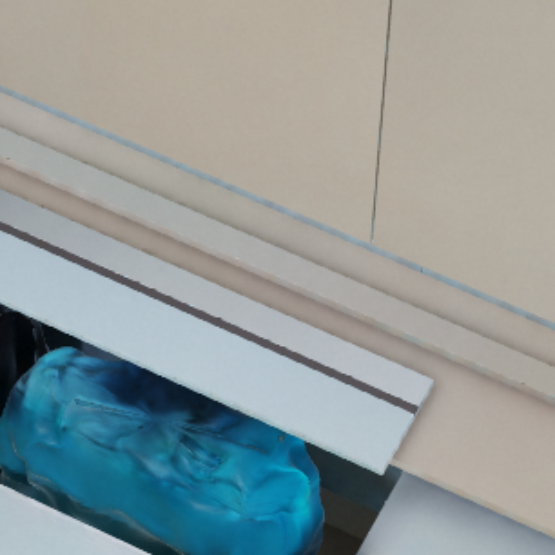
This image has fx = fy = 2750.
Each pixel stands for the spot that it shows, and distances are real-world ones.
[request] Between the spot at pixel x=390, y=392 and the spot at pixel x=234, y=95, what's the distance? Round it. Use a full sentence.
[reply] The distance of the spot at pixel x=390, y=392 from the spot at pixel x=234, y=95 is about 0.7 m.
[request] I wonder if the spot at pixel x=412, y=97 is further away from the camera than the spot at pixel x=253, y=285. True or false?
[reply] False.
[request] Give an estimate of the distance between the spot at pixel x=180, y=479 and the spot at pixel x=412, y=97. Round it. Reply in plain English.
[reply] Straight-line distance, the spot at pixel x=180, y=479 to the spot at pixel x=412, y=97: 0.9 m.
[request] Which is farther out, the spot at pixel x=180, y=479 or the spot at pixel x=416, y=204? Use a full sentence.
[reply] Depth comparison of the spot at pixel x=180, y=479 and the spot at pixel x=416, y=204: the farther is the spot at pixel x=180, y=479.
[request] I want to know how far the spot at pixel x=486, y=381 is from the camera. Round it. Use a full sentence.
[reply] From the look of it, the spot at pixel x=486, y=381 is 3.2 m from the camera.
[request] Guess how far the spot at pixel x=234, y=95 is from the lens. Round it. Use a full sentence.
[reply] The spot at pixel x=234, y=95 lies at roughly 2.6 m from the camera.
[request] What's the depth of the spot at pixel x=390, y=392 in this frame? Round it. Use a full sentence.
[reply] From the viewpoint of this photo, the spot at pixel x=390, y=392 is 3.2 m away.
